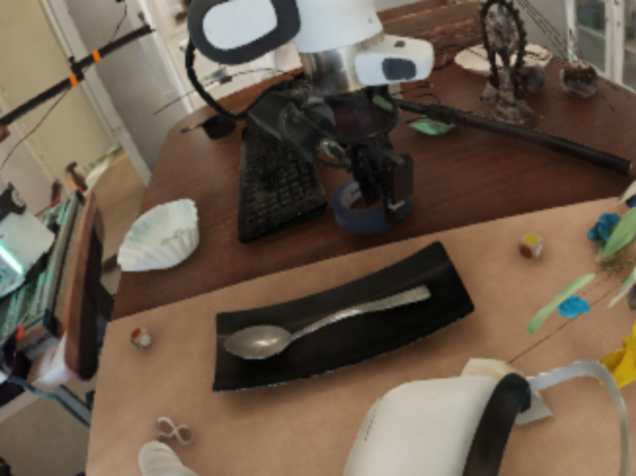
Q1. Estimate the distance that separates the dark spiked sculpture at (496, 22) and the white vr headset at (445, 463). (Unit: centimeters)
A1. About 61.8 cm

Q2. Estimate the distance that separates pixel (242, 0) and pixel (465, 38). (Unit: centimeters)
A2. About 91.0 cm

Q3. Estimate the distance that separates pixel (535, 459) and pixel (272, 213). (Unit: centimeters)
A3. About 46.1 cm

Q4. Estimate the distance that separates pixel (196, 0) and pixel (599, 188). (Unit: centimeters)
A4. About 51.8 cm

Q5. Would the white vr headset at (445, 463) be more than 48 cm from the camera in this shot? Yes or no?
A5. No

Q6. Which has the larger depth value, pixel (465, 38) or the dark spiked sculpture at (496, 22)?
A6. Pixel (465, 38)

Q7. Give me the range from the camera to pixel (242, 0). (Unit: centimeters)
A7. About 32.1 cm

